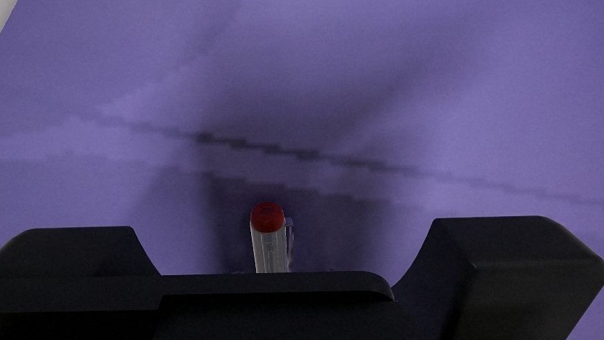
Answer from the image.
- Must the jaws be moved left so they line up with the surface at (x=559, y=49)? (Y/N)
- N
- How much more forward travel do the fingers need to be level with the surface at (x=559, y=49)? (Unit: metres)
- 0.005 m
